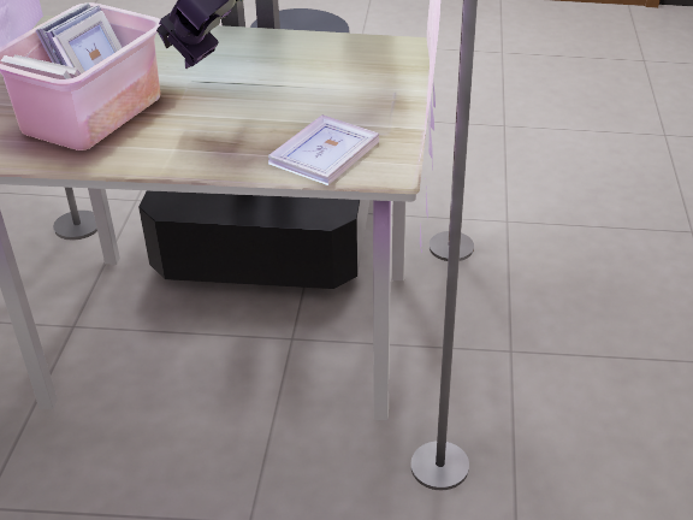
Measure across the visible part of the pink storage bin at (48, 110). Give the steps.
True size ≈ 32.5 cm
Opposite edges: (15, 114), (154, 36)
Apparent size = sqrt((154 - 15)^2 + (114 - 36)^2) = 159 px
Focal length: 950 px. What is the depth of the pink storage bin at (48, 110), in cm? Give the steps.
Distance = focal length * true size / apparent size = 950 * 32.5 / 159 = 194.2 cm
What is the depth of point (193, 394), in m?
2.435
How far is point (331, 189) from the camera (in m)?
1.883
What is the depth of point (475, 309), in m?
2.737
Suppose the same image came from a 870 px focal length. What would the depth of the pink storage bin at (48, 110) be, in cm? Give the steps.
Distance = focal length * true size / apparent size = 870 * 32.5 / 159 = 177.8 cm
